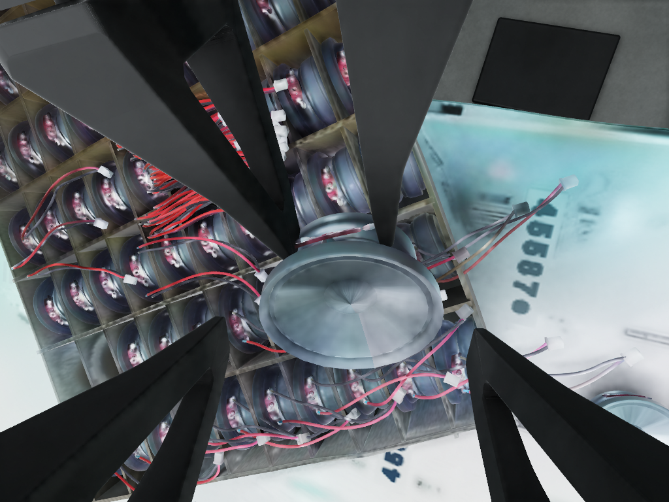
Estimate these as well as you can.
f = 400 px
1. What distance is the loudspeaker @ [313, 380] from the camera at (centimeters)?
25.5
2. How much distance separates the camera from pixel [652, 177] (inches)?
9.2
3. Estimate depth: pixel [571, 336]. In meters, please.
0.256
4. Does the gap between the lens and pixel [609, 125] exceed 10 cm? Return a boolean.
True
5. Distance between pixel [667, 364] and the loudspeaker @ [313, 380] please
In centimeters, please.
21.4
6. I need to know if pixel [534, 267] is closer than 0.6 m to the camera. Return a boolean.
True
